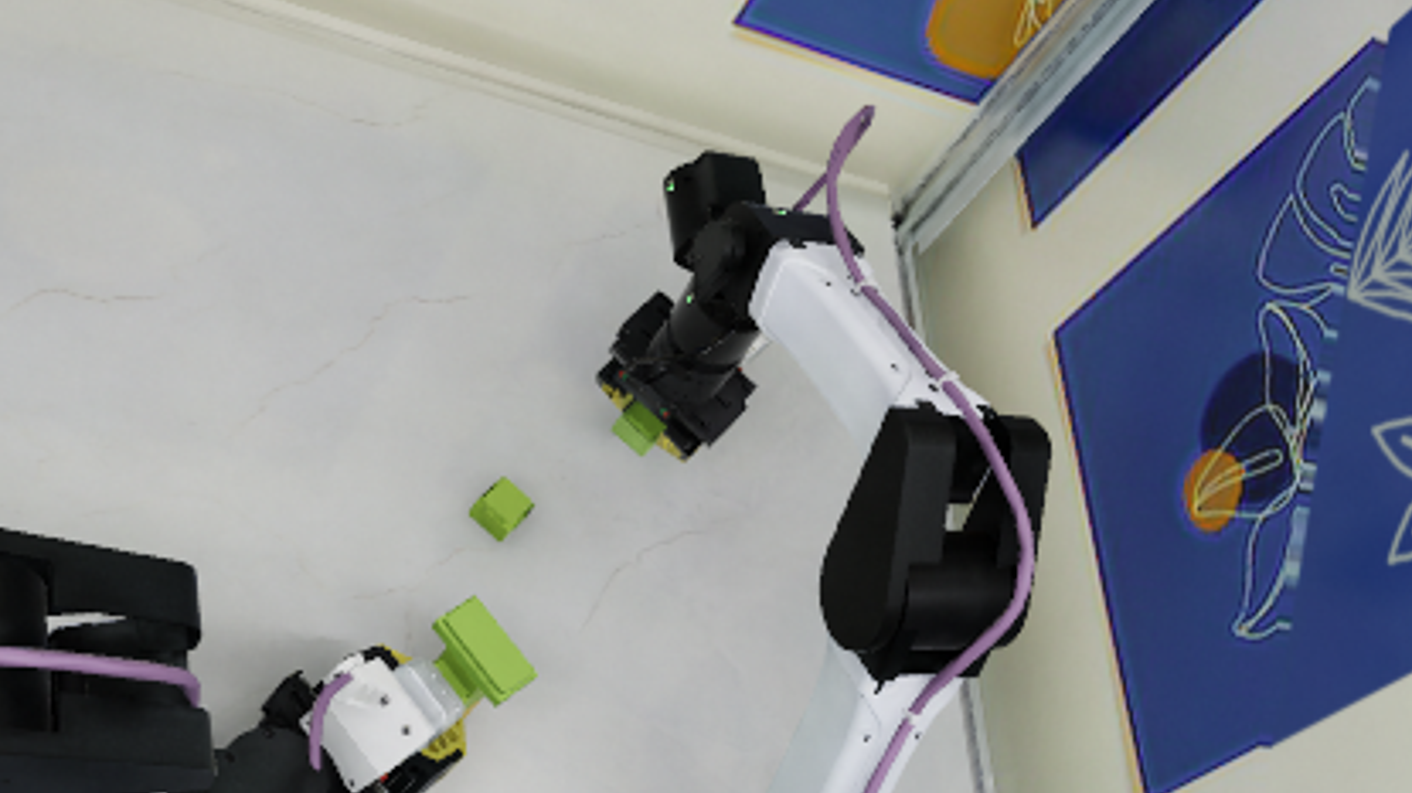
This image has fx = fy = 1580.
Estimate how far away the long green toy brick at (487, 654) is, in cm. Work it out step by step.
Actual size: about 6.4 cm
Opposite edges: (452, 609), (517, 691)
Apparent size = sqrt((517 - 452)^2 + (691 - 609)^2) = 105 px
Distance = focal length * actual size / apparent size = 1580 * 6.4 / 105 = 96.3 cm
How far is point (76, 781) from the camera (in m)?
0.588
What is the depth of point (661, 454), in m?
1.242
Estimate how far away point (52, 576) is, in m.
0.599
